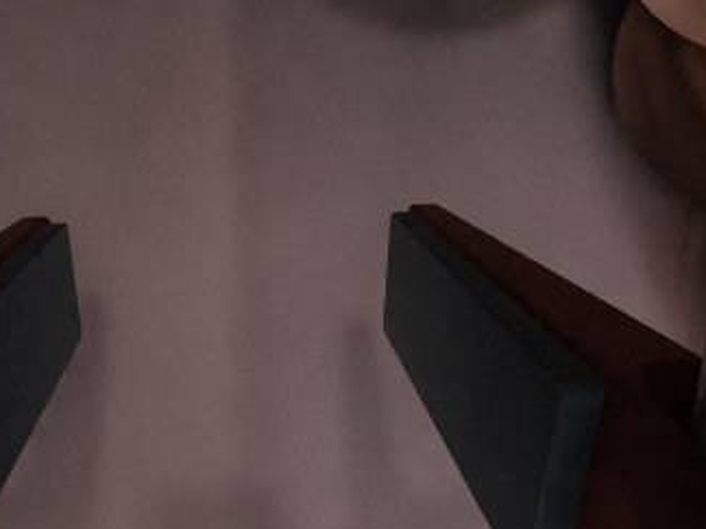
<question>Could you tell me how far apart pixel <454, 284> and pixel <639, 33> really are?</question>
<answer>173 mm</answer>
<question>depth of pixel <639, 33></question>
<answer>224 mm</answer>
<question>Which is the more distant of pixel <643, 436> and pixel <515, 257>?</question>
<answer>Pixel <515, 257></answer>
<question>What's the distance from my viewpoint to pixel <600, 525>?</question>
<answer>52 mm</answer>
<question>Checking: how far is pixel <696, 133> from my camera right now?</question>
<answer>221 mm</answer>
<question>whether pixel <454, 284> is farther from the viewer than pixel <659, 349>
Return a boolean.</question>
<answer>True</answer>
